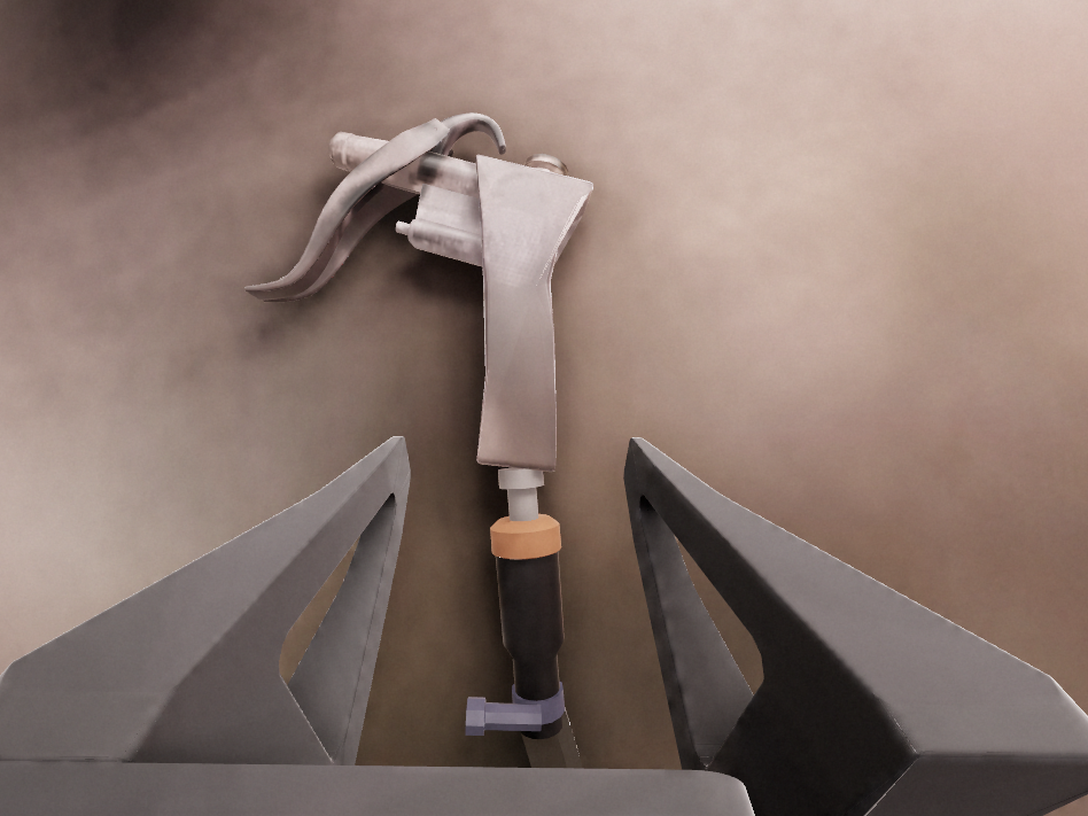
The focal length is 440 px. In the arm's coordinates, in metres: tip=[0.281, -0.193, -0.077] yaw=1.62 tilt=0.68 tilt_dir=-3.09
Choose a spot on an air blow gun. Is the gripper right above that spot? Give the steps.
Air blow gun: pixel (480, 220)
Spot straight below the gripper: (516, 452)
Offset right in the picture ≈ -0.012 m
Offset up in the picture ≈ 0.075 m
Picture right, in the arm's axes = (cos(yaw), sin(yaw)) = (cos(1.62), sin(1.62)) = (-0.049, 0.999)
Picture up, in the arm's axes = (-sin(yaw), cos(yaw)) = (-0.999, -0.049)
Move = offset right · picture right + offset up · picture up = -0.012 · (-0.049, 0.999) + 0.075 · (-0.999, -0.049) = (-0.074, -0.016) m
New position = tip + move = (0.281, -0.193) + (-0.074, -0.016) = (0.207, -0.209) m
Length of the move = √((-0.074)² + (-0.016)²) = 0.076 m
Lined up (within 0.02 m)? 0.076 ≥ 0.02, so no
